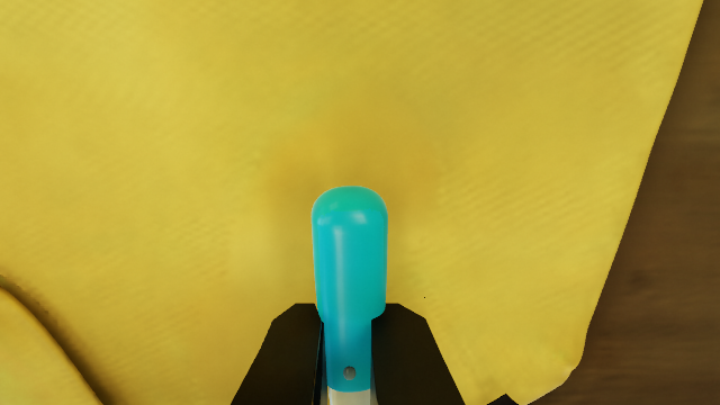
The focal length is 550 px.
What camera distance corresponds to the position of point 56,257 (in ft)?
0.499

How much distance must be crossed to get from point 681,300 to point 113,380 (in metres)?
0.176

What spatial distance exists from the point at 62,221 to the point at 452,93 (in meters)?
0.106

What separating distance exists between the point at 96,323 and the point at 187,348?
2.7cm

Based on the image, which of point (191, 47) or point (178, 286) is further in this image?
point (178, 286)

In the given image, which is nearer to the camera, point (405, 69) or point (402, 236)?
point (405, 69)

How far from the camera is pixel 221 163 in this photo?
5.46 inches

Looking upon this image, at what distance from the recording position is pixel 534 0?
120 mm

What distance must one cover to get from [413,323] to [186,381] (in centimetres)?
10.0

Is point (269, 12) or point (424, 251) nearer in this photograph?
point (269, 12)

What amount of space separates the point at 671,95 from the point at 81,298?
165mm

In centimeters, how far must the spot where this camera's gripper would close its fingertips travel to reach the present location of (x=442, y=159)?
5.0

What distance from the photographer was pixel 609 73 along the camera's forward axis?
12.8 centimetres

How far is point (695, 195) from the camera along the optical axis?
147 mm

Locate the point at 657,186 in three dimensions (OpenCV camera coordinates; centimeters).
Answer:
(7.8, -0.4, 14.5)

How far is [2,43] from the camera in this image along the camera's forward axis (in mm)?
124

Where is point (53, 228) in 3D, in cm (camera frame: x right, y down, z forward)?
(-8.2, 0.7, 14.8)

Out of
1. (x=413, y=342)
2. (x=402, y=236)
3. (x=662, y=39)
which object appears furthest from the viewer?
(x=402, y=236)

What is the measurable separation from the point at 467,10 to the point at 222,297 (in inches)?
3.99

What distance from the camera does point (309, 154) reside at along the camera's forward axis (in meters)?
0.138

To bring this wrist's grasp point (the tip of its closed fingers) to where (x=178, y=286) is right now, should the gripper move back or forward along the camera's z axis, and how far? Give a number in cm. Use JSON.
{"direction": "forward", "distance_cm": 3.6}

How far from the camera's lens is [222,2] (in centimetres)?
12.0

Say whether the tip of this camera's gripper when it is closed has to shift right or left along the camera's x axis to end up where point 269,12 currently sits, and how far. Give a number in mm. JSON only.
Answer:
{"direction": "left", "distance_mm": 18}

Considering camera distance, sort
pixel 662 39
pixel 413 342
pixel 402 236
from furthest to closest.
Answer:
pixel 402 236 > pixel 662 39 > pixel 413 342

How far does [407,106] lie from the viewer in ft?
0.431

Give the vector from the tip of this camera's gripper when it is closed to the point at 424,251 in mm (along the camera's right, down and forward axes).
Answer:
(20, -17, 30)

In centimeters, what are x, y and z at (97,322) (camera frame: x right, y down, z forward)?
(-7.8, 3.5, 16.4)
